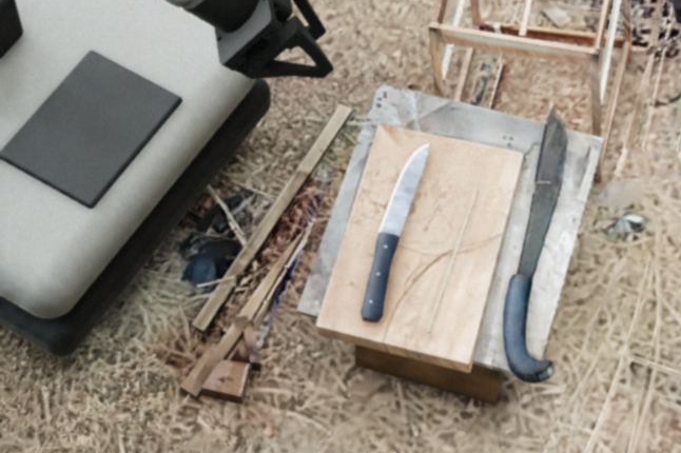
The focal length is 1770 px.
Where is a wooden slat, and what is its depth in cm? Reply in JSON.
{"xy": [257, 296], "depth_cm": 237.3}
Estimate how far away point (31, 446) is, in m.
2.267
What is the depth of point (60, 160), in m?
2.246
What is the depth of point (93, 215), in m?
2.214
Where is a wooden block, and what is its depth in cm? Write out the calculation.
Position in the image: (415, 269)
Edge pixels: (391, 353), (447, 136)
Size in pixels = sqrt((447 - 391)^2 + (353 - 136)^2) = 224 px
Real size: about 29.4 cm
Depth = focal length * real size / size in pixels = 1770 * 29.4 / 224 = 232.3 cm
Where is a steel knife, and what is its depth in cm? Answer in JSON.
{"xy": [397, 205], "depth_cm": 220.4}
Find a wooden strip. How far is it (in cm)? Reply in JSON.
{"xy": [249, 252], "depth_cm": 241.1}
